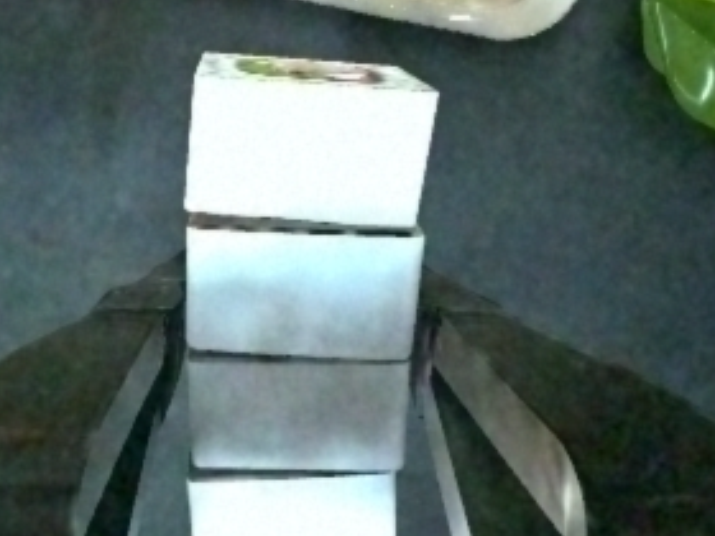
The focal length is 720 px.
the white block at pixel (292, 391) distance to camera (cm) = 12
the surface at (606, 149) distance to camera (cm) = 22
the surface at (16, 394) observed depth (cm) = 8
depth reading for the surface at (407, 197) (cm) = 11
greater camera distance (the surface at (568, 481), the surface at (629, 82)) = surface at (629, 82)
